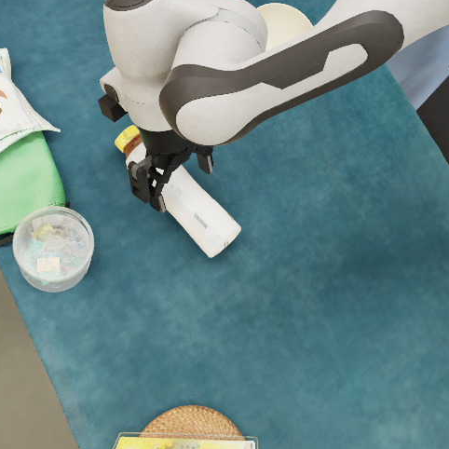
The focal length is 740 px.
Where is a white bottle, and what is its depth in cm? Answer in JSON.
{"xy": [220, 224], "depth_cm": 104.0}
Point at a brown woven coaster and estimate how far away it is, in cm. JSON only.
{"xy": [212, 424], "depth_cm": 100.6}
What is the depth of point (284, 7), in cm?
119.1
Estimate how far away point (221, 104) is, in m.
0.74
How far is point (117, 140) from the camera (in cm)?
107.3
